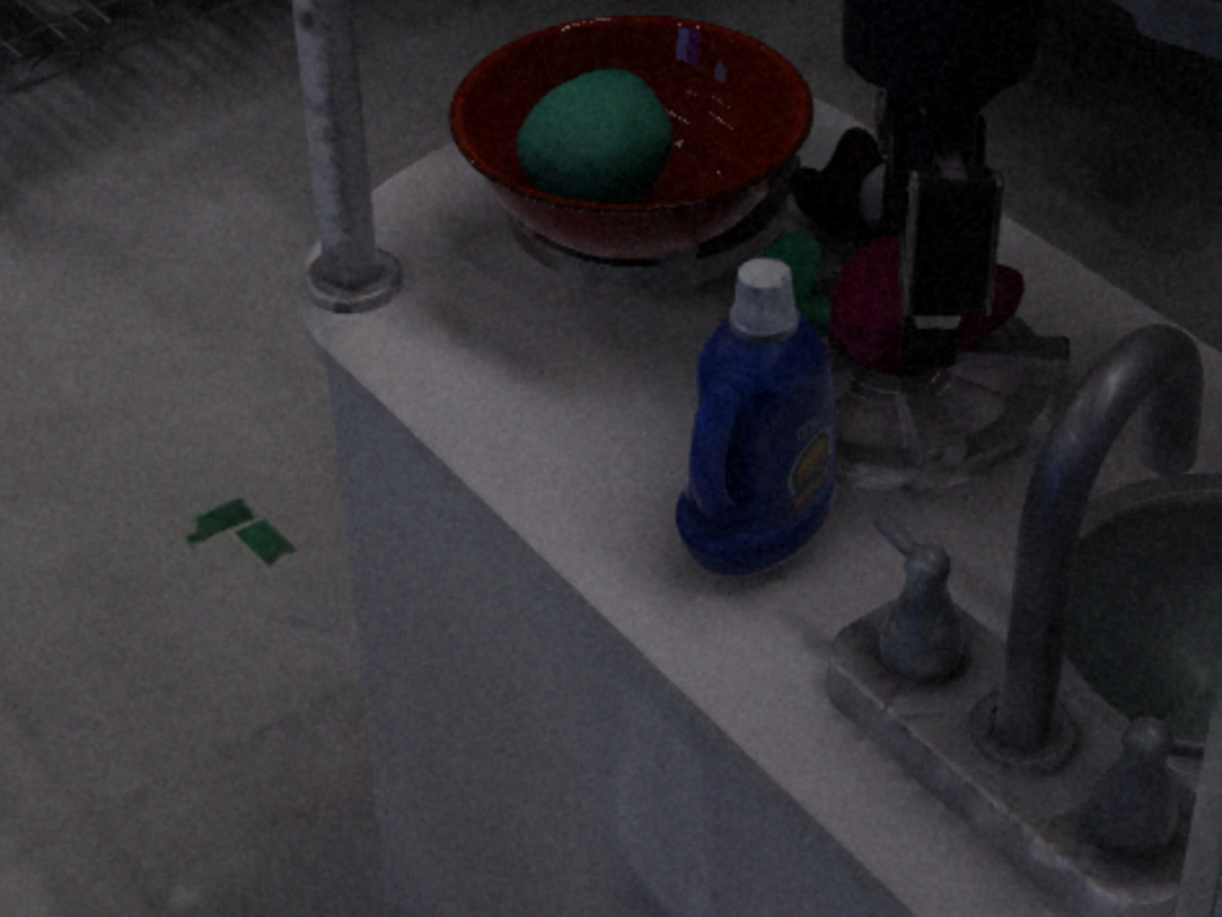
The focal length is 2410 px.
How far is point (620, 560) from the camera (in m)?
0.939
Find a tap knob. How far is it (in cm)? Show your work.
Position in the image: (912, 615)
Edges: (915, 541), (923, 681)
Span in pixels = √((923 - 915)² + (681 - 541)²) = 140 px
Real span ≈ 5.1 cm
Depth = focal length · real span / span in pixels = 2410 · 5.1 / 140 = 87.8 cm
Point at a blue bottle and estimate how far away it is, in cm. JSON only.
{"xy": [780, 464], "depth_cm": 89.3}
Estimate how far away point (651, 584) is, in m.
0.927
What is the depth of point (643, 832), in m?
0.974
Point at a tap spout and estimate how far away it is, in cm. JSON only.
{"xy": [1143, 356], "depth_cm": 76.0}
